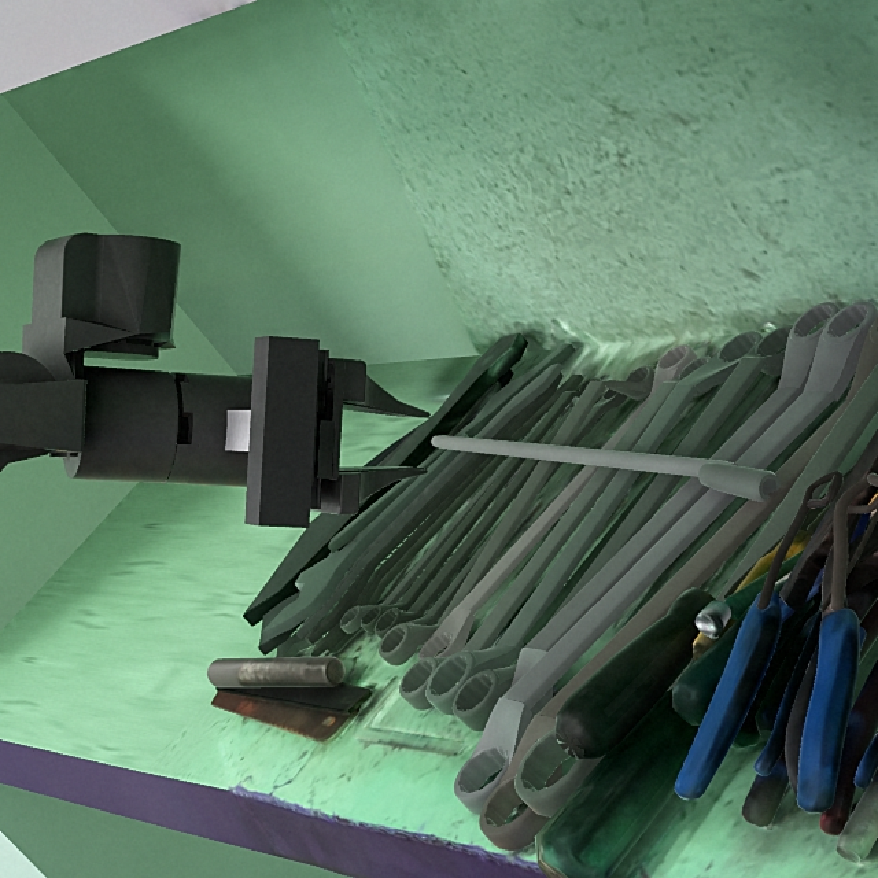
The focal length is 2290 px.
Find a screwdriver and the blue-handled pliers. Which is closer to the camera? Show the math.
Screwdriver: at (670, 637), depth ≈ 106.0 cm
Blue-handled pliers: at (834, 668), depth ≈ 96.3 cm
Comparison: 96.3 < 106.0
Closer to the camera: blue-handled pliers
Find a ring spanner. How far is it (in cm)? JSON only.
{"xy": [493, 624], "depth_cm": 126.4}
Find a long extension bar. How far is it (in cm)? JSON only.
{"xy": [720, 480], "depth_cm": 118.7}
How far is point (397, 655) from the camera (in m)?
1.278
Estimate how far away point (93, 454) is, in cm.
113.0
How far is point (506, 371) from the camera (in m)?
1.507
